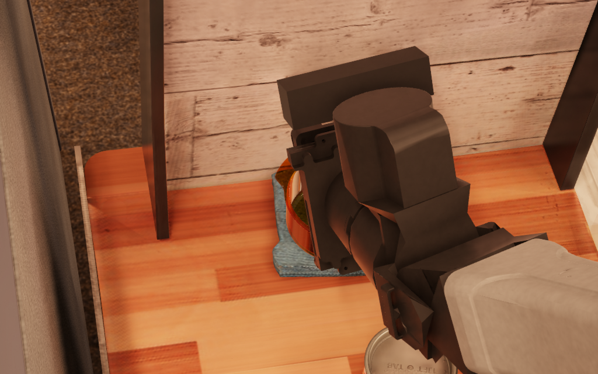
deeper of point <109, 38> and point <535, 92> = point <109, 38>
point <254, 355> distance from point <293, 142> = 18.4 cm
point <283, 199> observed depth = 101.3 cm
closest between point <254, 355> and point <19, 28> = point <254, 355>
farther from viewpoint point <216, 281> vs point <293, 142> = point <216, 281>
